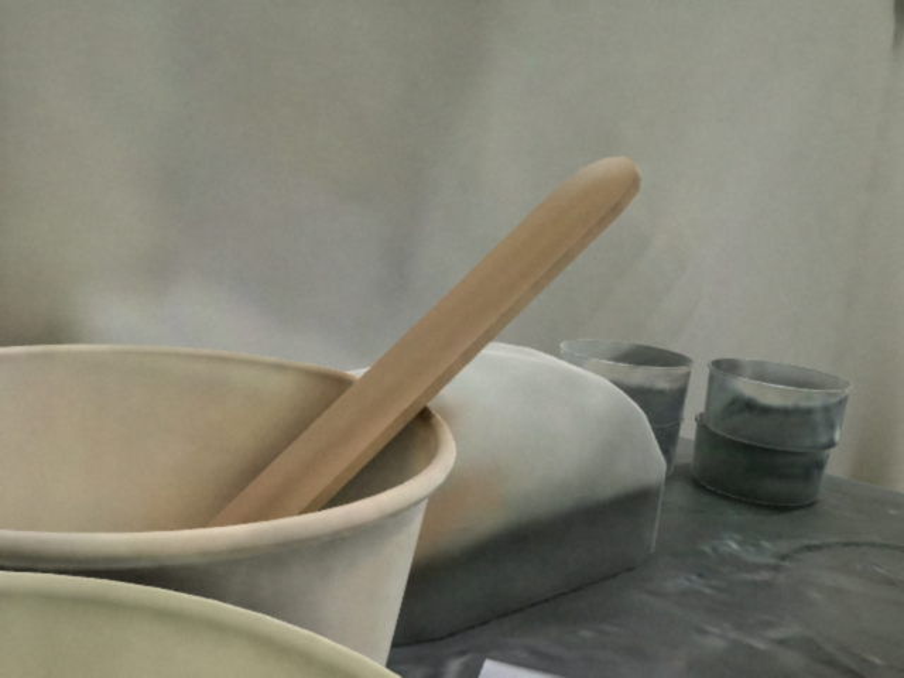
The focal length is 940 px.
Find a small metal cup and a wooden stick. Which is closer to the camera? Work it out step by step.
Small metal cup: at (769, 408), depth ≈ 26.7 cm
Wooden stick: at (569, 235), depth ≈ 11.5 cm
Comparison: 11.5 < 26.7
Closer: wooden stick
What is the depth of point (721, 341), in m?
0.522
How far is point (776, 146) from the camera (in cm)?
53.9
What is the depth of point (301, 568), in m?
0.079
